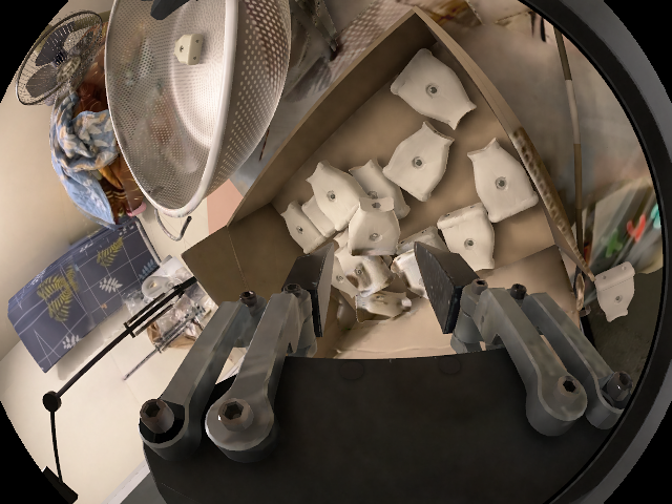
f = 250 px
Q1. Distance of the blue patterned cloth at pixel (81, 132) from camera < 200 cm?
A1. Yes

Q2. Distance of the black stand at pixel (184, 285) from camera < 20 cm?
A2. No

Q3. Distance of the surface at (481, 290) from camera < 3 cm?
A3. No

